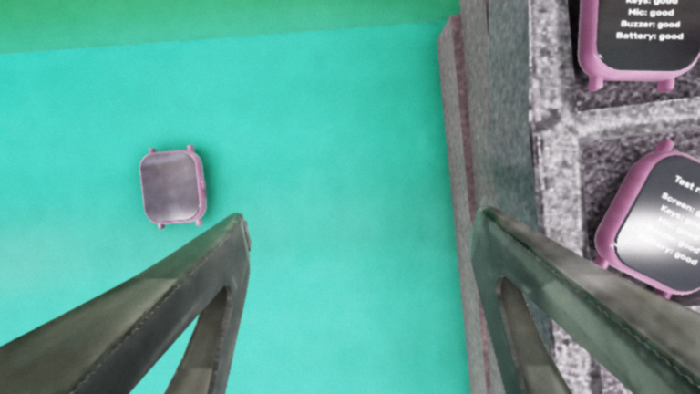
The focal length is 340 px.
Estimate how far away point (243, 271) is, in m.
0.088
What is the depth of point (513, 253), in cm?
7.1
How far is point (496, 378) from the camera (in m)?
0.179
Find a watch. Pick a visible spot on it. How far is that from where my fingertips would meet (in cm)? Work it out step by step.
Where the fingertips would meet: at (361, 227), depth ≈ 9.5 cm
Watch: at (169, 194), depth ≈ 21.0 cm
Ahead = object depth - fingertip depth = 21.0 - 9.5 = 11.5 cm
Right of the fingertips ≈ -11.3 cm
Down from the fingertips ≈ -1.0 cm
Total distance = √(ahead² + right² + down²) = √(11.5² + (-11.3)² + (-1.0)²) = 16.2 cm
